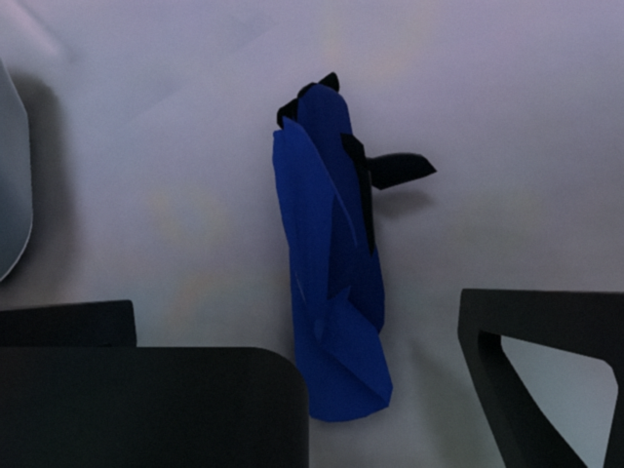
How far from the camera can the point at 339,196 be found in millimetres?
176

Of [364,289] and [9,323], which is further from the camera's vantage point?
[364,289]

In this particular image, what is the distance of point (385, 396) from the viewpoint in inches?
6.64

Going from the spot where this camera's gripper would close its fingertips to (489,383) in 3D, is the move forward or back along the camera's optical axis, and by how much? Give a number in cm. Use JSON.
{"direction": "back", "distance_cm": 2.1}

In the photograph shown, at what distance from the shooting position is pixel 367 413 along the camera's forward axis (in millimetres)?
177

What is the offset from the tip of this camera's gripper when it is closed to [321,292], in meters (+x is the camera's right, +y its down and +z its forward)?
(0.007, -0.002, 0.037)

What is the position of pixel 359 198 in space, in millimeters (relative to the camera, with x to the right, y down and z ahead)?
(19, -14, 186)

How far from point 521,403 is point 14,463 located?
9.7 centimetres

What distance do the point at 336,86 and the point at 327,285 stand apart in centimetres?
10.9

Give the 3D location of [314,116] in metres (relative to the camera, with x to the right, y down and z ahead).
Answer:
(0.001, -0.049, 0.192)

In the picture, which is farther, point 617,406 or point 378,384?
point 378,384

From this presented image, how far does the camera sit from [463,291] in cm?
12.2

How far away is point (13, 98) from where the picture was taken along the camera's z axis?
222mm

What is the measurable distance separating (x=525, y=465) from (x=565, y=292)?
0.038 m

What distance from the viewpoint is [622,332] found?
6.3 cm

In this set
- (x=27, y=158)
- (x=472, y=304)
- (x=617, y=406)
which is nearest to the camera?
(x=617, y=406)

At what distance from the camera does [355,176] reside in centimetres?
19.1

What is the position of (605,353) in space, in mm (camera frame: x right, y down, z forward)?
(43, 17, 67)

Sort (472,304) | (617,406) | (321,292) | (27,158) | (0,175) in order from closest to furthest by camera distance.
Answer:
(617,406) → (472,304) → (321,292) → (0,175) → (27,158)

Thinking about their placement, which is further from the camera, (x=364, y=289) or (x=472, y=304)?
(x=364, y=289)

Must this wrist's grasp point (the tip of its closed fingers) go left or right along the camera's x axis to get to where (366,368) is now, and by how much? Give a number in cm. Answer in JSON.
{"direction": "right", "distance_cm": 2.3}

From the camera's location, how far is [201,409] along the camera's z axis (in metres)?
0.037

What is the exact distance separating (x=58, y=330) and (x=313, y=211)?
98 mm

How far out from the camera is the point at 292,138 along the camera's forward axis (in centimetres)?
18.0

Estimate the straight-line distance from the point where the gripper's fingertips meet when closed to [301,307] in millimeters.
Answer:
60

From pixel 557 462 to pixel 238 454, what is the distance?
8.3cm
